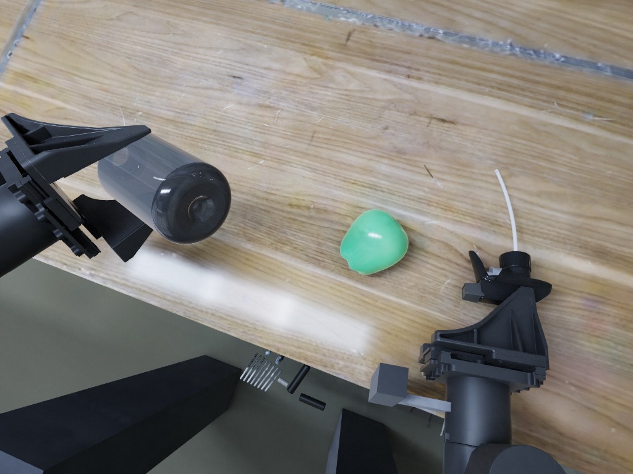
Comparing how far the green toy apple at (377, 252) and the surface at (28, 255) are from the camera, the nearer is the surface at (28, 255).
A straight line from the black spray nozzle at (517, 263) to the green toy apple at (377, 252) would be 152 millimetres long.
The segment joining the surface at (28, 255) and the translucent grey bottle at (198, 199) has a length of 151 millimetres.
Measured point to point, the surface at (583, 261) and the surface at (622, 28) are 321 millimetres apart.
